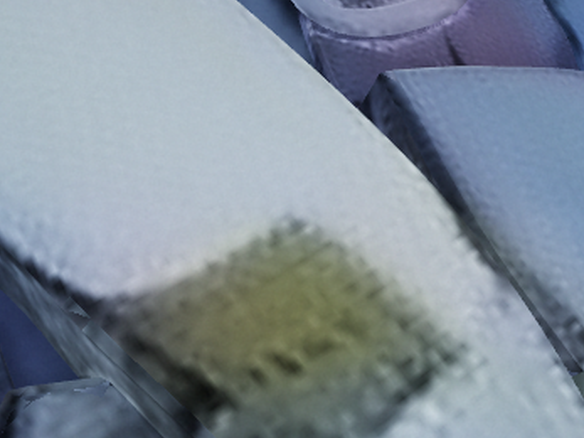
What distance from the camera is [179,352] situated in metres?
0.085

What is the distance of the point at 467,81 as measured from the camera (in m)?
0.138

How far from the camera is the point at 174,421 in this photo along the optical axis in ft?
0.271

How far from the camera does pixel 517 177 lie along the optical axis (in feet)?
0.418

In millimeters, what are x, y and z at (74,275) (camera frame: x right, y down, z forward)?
(-29, 8, 89)

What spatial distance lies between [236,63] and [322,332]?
0.049 m

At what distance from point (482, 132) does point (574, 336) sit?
4.4 cm

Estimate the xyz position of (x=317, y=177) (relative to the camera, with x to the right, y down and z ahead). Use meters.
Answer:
(0.004, -0.006, 0.103)

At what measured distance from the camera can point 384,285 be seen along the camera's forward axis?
0.316ft

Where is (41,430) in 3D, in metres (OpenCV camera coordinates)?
(-0.032, 0.027, 0.083)

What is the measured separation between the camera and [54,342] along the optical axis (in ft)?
0.330

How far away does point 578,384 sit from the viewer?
0.322 feet

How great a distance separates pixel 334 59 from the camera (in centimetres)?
15.2

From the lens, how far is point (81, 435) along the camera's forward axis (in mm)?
83
